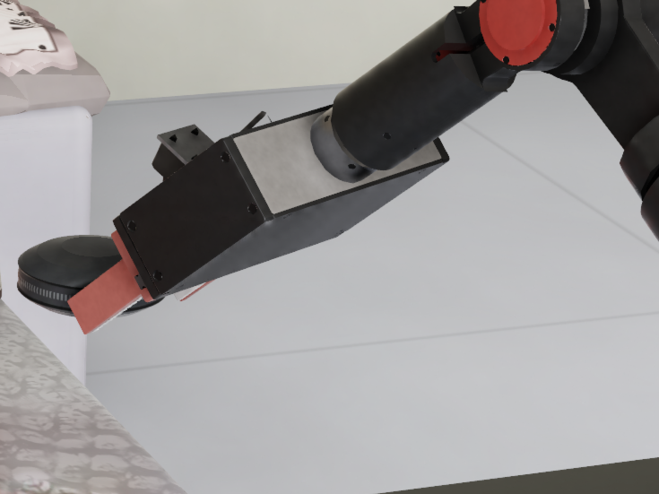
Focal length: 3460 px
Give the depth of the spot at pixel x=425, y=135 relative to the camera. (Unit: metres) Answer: 1.58
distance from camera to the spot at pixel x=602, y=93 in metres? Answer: 1.54
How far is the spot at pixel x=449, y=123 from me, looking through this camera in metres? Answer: 1.57
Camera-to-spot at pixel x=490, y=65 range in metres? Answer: 1.54
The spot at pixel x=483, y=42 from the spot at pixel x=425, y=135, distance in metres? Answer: 0.05
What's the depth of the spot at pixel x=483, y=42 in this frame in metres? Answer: 1.55
